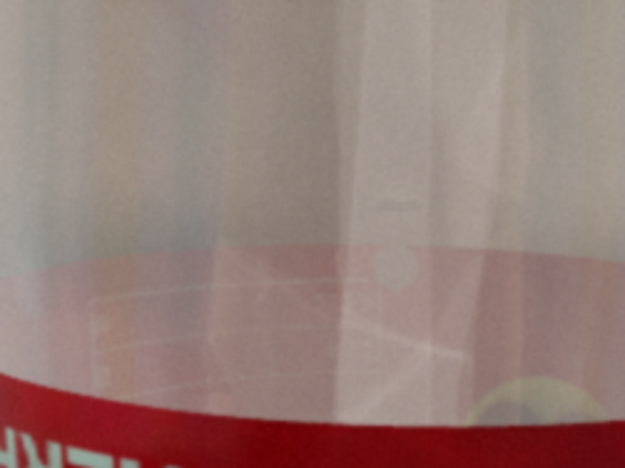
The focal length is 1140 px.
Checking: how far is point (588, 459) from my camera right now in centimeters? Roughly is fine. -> 5
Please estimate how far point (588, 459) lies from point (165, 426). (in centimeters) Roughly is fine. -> 2
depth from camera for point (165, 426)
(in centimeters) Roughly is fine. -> 5
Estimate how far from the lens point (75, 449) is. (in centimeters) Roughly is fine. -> 6
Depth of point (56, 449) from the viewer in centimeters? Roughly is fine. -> 6
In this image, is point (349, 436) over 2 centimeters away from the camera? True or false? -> True.
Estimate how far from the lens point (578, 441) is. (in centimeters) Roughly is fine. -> 5
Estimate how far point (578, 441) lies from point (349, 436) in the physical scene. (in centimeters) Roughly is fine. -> 1
